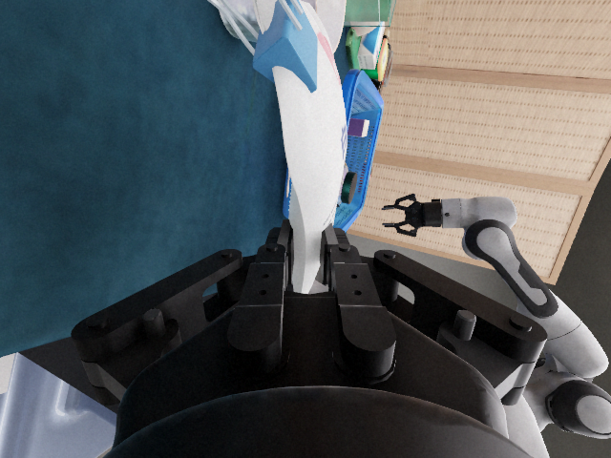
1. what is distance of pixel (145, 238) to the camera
About 22.9 cm.
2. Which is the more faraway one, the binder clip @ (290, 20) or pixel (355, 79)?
That's pixel (355, 79).
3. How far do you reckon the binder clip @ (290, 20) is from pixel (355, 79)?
Looks like 30.4 cm.
